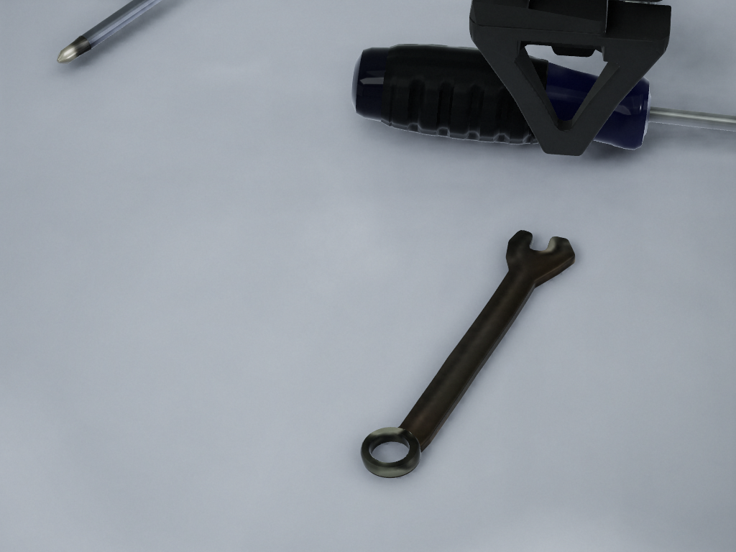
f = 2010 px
<question>How far away from the viewer does the dark brown combination wrench at 504,304 sit?
a. 146.9 cm
b. 34.2 cm
c. 70.9 cm</question>
<answer>c.</answer>
<question>What distance is the spot at 461,125 from the camera at?
a. 37.6 cm
b. 152.5 cm
c. 75.8 cm
d. 18.7 cm</question>
<answer>c.</answer>
<question>How far off is the spot at 582,32 from whoever took this picture?
a. 67.4 cm
b. 46.3 cm</question>
<answer>a.</answer>
<question>quick q: the spot at 483,68 under 140 cm from the cam?
a. Yes
b. No</question>
<answer>a.</answer>
<question>What is the true 3D distance from the spot at 582,32 to the dark brown combination wrench at 504,304?
a. 5.8 cm
b. 17.6 cm
c. 3.3 cm
d. 10.1 cm</question>
<answer>d.</answer>
<question>What distance is the spot at 456,82 from the camera at?
a. 40.9 cm
b. 75.2 cm</question>
<answer>b.</answer>
